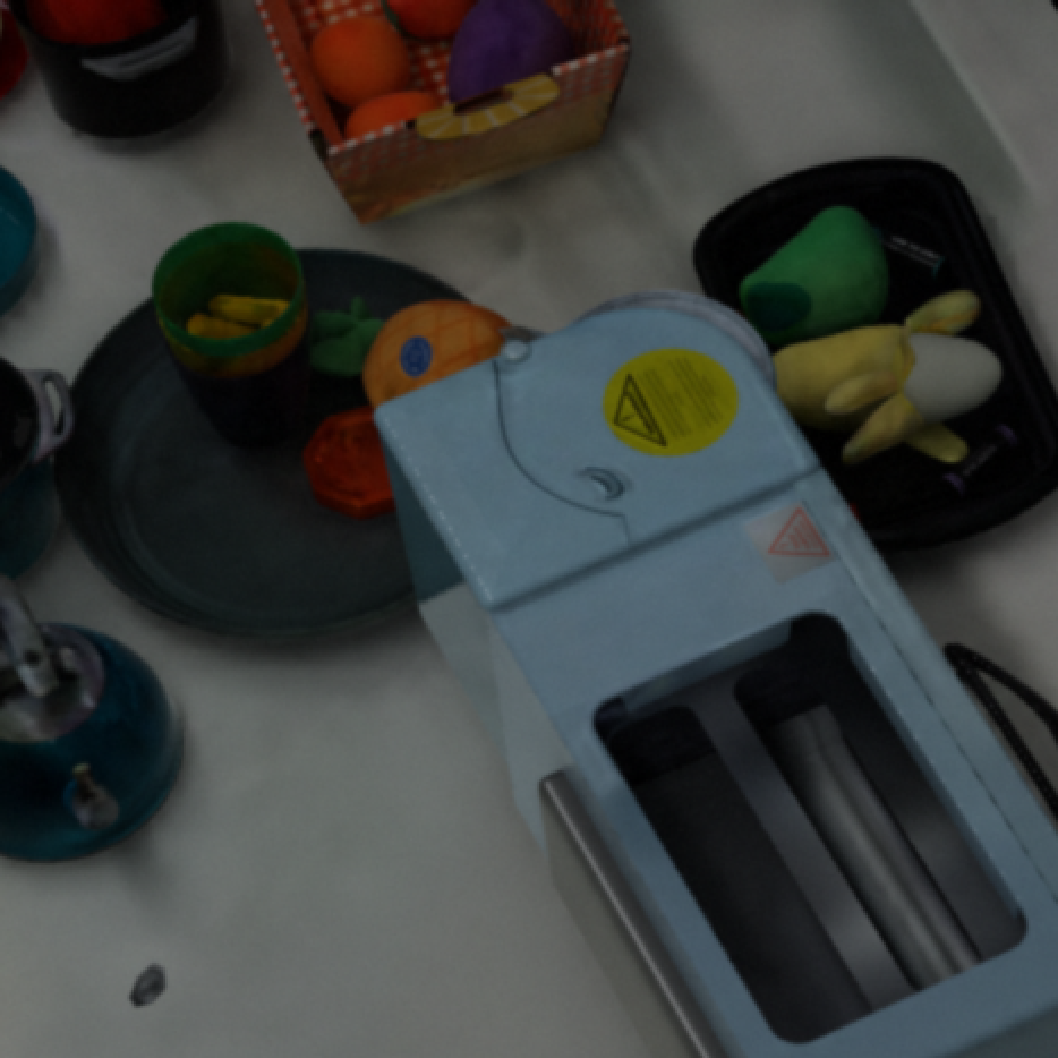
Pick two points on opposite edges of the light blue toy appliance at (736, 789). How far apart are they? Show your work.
Actual size: about 23.3 cm
Edges: (552, 883), (989, 661)
Size in pixels = sqrt((989 - 552)^2 + (883 - 661)^2) = 490 px
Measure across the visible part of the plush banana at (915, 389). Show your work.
Actual size: about 10.6 cm
Edges: (808, 425), (998, 362)
Size in pixels = sqrt((998 - 808)^2 + (425 - 362)^2) = 200 px
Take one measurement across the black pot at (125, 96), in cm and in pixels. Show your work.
Actual size: about 10.8 cm
Edges: (36, 70), (230, 70)
Size in pixels = 230 - 36 = 194 px
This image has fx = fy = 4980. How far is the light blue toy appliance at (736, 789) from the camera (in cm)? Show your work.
Distance = focal length * actual size / size in pixels = 4980 * 23.3 / 490 = 236.8 cm
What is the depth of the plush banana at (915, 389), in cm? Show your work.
Distance = focal length * actual size / size in pixels = 4980 * 10.6 / 200 = 263.9 cm
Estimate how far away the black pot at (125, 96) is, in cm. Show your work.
Distance = focal length * actual size / size in pixels = 4980 * 10.8 / 194 = 277.2 cm
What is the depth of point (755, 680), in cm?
238.8
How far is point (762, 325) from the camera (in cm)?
263.7
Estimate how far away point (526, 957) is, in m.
2.47
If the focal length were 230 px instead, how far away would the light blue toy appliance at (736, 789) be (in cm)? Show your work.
Distance = focal length * actual size / size in pixels = 230 * 23.3 / 490 = 10.9 cm
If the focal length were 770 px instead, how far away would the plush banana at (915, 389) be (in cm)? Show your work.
Distance = focal length * actual size / size in pixels = 770 * 10.6 / 200 = 40.8 cm
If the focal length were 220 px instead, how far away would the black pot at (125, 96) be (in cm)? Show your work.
Distance = focal length * actual size / size in pixels = 220 * 10.8 / 194 = 12.2 cm
